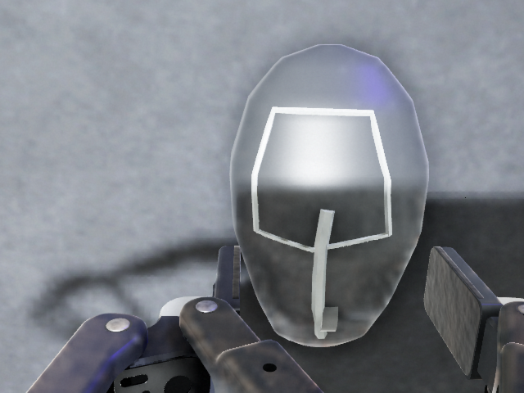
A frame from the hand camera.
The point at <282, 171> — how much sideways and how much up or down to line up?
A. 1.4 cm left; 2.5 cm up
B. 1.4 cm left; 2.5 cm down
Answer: A
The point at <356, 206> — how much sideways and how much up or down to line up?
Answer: 1.1 cm right; 1.3 cm up
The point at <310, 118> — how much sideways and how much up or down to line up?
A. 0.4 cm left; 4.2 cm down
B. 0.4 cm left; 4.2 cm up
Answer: B
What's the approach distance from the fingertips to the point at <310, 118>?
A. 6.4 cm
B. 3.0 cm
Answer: B
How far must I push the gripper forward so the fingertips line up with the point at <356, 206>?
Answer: 2.0 cm
